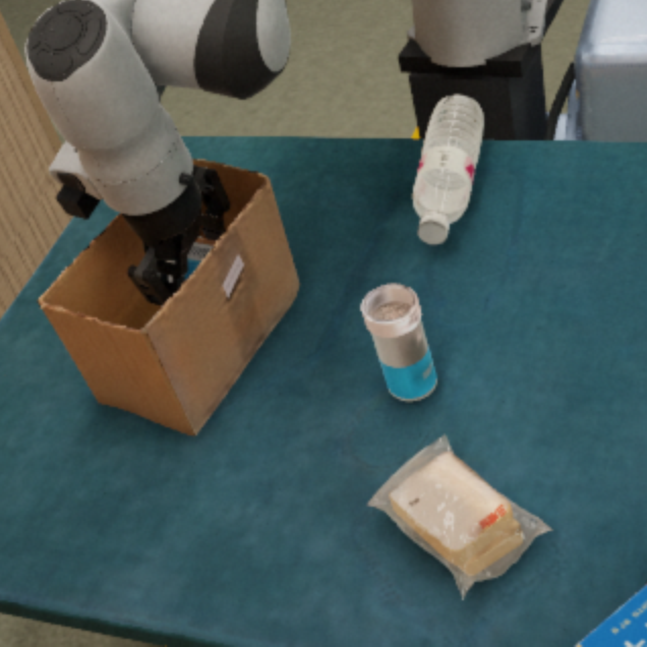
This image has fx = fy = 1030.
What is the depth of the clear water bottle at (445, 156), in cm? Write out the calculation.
Physical size ≈ 6.2 cm
Edges: (421, 151), (475, 163)
Size in the image = sqrt((475 - 421)^2 + (163 - 151)^2) = 55 px
Depth = focal length * physical size / size in the image = 1030 * 6.2 / 55 = 116.1 cm
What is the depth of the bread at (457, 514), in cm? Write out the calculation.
Physical size ≈ 12.6 cm
Edges: (405, 462), (510, 567)
Size in the image = sqrt((510 - 405)^2 + (567 - 462)^2) = 148 px
Depth = focal length * physical size / size in the image = 1030 * 12.6 / 148 = 87.7 cm
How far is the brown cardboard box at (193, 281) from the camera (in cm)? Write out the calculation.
Physical size ≈ 26.8 cm
Edges: (93, 392), (274, 193)
Size in the image = sqrt((274 - 93)^2 + (392 - 193)^2) = 269 px
Depth = focal length * physical size / size in the image = 1030 * 26.8 / 269 = 102.6 cm
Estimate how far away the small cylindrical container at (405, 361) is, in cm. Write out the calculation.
Physical size ≈ 4.6 cm
Edges: (382, 369), (430, 355)
Size in the image = sqrt((430 - 382)^2 + (369 - 355)^2) = 50 px
Depth = focal length * physical size / size in the image = 1030 * 4.6 / 50 = 94.8 cm
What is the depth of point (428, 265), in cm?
110.5
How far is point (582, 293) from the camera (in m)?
1.026
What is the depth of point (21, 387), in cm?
110.2
